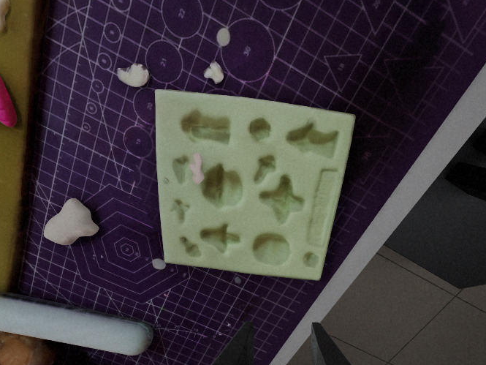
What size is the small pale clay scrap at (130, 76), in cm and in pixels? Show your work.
Real size ~ 1.8 cm
Endpoints: (119, 80), (148, 71)
Size in the image = sqrt((148 - 119)**2 + (80 - 71)**2) = 30 px
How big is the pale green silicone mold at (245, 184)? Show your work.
Real size ~ 11.2 cm
Endpoints: (157, 173), (338, 197)
Size in the image = sqrt((338 - 157)**2 + (197 - 173)**2) = 183 px
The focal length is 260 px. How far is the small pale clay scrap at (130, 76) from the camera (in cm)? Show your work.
Distance from the camera = focal length * real size / size in the image = 260 * 1.8 / 30 = 15.6 cm
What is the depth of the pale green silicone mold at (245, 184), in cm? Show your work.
Distance from the camera = focal length * real size / size in the image = 260 * 11.2 / 183 = 15.9 cm
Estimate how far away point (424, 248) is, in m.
0.736
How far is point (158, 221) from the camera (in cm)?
18.4
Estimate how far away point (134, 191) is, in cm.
17.6
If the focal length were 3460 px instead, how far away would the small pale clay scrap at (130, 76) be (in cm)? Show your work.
Distance from the camera = focal length * real size / size in the image = 3460 * 1.8 / 30 = 207.6 cm
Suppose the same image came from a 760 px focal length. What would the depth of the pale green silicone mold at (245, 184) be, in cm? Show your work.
Distance from the camera = focal length * real size / size in the image = 760 * 11.2 / 183 = 46.5 cm
